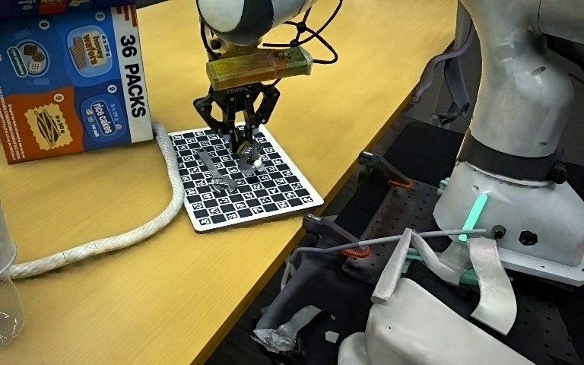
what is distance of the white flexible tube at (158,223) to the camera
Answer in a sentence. I'd estimate 0.738 m.
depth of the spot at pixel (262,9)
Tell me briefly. Approximately 0.586 m.
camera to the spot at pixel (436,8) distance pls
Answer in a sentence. It's 2.089 m away.
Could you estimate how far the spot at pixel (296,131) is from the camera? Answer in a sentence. The depth is 1.054 m.
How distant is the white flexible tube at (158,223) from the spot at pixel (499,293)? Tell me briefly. Looks like 0.442 m.
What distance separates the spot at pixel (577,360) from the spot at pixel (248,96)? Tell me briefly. Estimated: 0.557 m.
